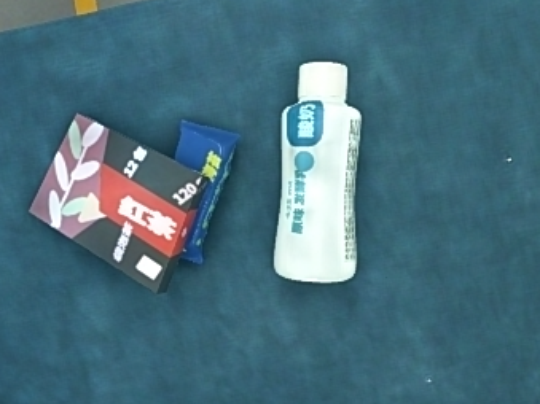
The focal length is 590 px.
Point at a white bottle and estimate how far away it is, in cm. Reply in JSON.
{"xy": [335, 132], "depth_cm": 44.5}
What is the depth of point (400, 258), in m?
0.507
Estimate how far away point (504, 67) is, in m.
0.498
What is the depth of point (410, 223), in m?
0.506
